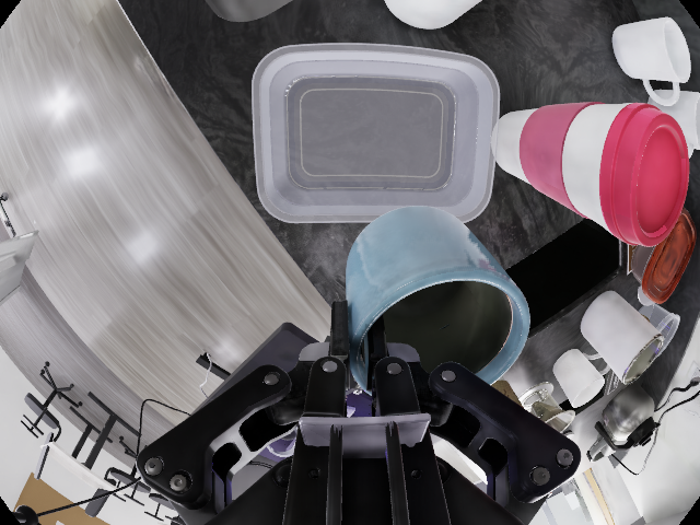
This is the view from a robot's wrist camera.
Input: Relative to the camera, is the plastic container at pixel (417, 108) farther off than pixel (533, 435)? Answer yes or no.
Output: Yes
Input: How far into the scene is the white cup at pixel (631, 350), counting from the camera in m?
Output: 0.249
Input: How far back from pixel (593, 115) is pixel (171, 42) along the optical axis in m?
Output: 0.077
Input: Tell me by how much pixel (53, 153) is farther from the camera than pixel (607, 166). Give it in m.
Output: 0.815
